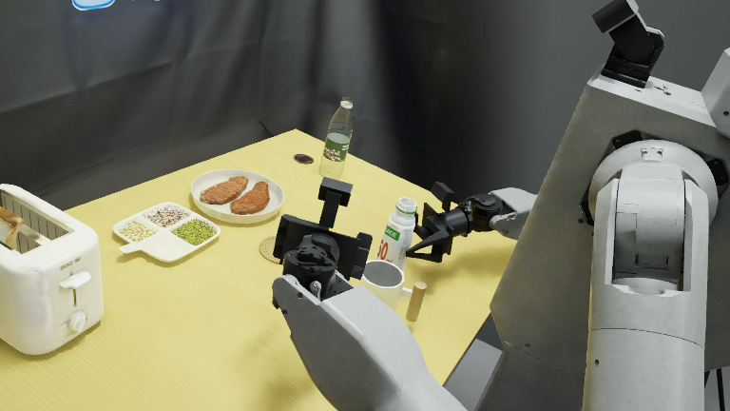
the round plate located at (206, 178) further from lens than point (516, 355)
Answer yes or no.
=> yes
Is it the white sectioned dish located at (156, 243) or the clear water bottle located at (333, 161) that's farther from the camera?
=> Ranking the white sectioned dish located at (156, 243) and the clear water bottle located at (333, 161) by depth, the farther comes out as the clear water bottle.
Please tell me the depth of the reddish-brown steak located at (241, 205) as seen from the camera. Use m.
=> From where the picture was taken, the reddish-brown steak located at (241, 205) is about 1.199m away.
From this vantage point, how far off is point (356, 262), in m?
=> The camera is separated from point (356, 262) by 0.761m.
